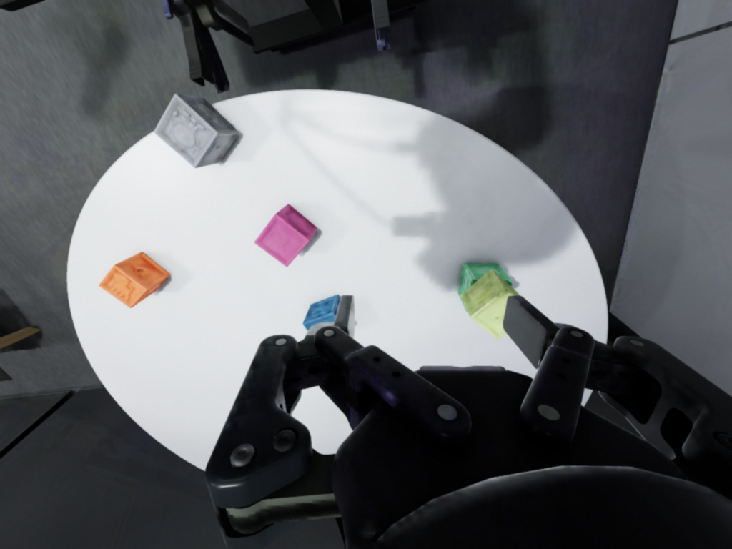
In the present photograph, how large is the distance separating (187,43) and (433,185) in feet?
1.154

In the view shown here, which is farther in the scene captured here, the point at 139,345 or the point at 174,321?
the point at 139,345

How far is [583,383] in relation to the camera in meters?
0.082

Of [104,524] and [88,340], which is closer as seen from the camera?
[88,340]

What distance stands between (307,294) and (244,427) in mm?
402

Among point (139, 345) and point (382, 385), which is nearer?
point (382, 385)

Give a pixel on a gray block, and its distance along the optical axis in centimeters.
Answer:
(195, 133), 31.9 centimeters

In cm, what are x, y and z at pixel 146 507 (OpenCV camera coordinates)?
(-81.6, 86.4, 104.3)

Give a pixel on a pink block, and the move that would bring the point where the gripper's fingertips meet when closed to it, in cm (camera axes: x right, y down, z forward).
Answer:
[298,232], offset (-12.3, -6.9, 19.0)

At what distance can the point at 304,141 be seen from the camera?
1.188 ft

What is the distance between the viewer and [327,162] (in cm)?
37.2

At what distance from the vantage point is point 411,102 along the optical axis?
3.176 feet

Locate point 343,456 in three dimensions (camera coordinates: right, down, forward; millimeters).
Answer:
(-6, 45, 69)

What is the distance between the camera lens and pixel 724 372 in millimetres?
829

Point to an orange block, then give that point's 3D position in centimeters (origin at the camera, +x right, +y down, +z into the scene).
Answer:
(126,275), at (-34.9, 0.2, 41.0)

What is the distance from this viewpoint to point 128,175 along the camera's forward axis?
0.396 meters

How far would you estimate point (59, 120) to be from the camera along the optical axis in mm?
1072

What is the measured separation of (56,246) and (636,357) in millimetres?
2001

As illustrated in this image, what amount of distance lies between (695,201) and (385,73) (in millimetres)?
1027

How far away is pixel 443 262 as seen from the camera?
428 mm
